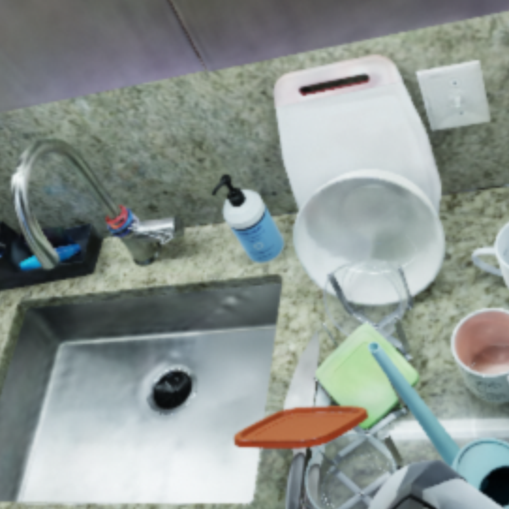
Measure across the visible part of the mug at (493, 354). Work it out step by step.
Physical span ≈ 12.2 cm
Edges: (493, 308), (493, 401)
Span in the image = 401 - 308 = 93 px
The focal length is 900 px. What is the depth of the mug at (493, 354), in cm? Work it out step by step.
Depth = focal length * physical span / span in the image = 900 * 12.2 / 93 = 118.1 cm
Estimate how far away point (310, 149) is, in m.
1.307
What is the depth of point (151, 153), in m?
1.434
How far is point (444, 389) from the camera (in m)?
1.237
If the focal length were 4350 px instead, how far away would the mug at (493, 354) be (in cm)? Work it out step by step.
Depth = focal length * physical span / span in the image = 4350 * 12.2 / 93 = 570.6 cm
